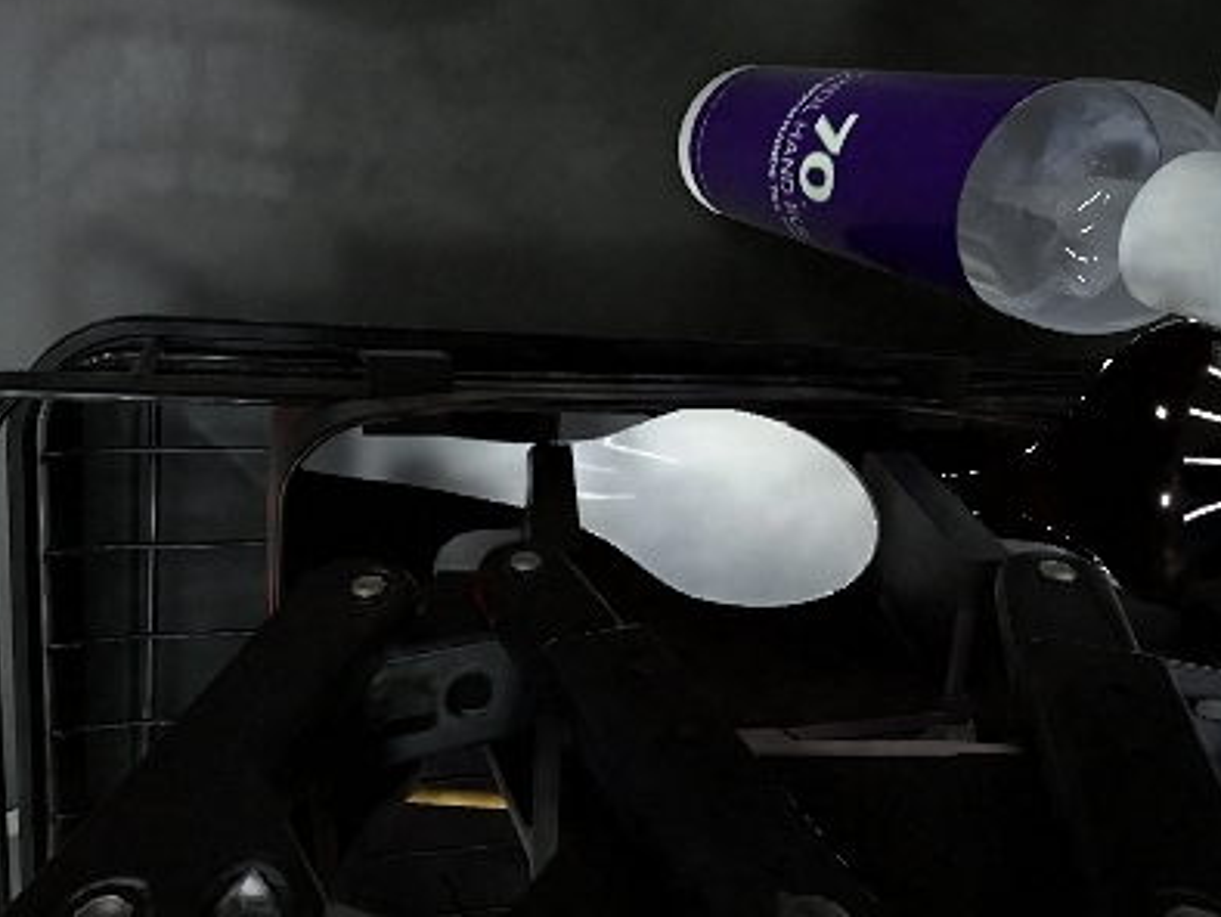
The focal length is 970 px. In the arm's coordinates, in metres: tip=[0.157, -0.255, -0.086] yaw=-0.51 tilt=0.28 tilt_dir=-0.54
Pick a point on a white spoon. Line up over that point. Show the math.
White spoon: pixel (674, 478)
Where the gripper would land: (677, 462)
Gap right in the picture: about 0.000 m
Gap up in the picture: about -0.004 m
Picture right, in the arm's axes = (cos(yaw), sin(yaw)) = (cos(-0.51), sin(-0.51)) = (0.873, -0.488)
Picture up, in the arm's axes = (-sin(yaw), cos(yaw)) = (0.488, 0.873)
Move = gap right * picture right + gap up * picture up = 0.000 * (0.873, -0.488) + (-0.004) * (0.488, 0.873) = (-0.002, -0.003) m
Target = tip + move = (0.157, -0.255) + (-0.002, -0.003) = (0.155, -0.258) m
Distance to move = sqrt((-0.002)^2 + (-0.003)^2) = 0.004 m
Lined up before the move (within 0.02 m)? 0.004 < 0.02, so yes
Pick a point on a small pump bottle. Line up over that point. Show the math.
Small pump bottle: pixel (999, 168)
Where the gripper would land: (677, 462)
Gap right in the picture: about 0.062 m
Gap up in the picture: about 0.051 m
Picture right, in the arm's axes = (cos(yaw), sin(yaw)) = (cos(-0.51), sin(-0.51)) = (0.873, -0.488)
Picture up, in the arm's axes = (-sin(yaw), cos(yaw)) = (0.488, 0.873)
Move = gap right * picture right + gap up * picture up = 0.062 * (0.873, -0.488) + 0.051 * (0.488, 0.873) = (0.079, 0.014) m
Target = tip + move = (0.157, -0.255) + (0.079, 0.014) = (0.236, -0.241) m
Distance to move = sqrt(0.079^2 + 0.014^2) = 0.080 m
Lined up before the move (within 0.02 m)? 0.080 >= 0.02, so no
